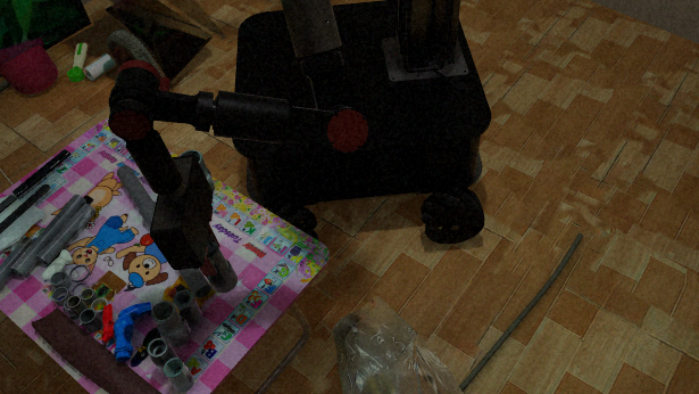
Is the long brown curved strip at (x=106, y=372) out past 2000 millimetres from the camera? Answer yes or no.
no
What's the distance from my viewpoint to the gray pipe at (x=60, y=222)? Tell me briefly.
Estimated at 1155 millimetres.
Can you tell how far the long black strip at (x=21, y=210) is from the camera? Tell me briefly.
1202 millimetres, roughly.
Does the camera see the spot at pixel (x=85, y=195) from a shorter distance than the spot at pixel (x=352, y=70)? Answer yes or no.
yes
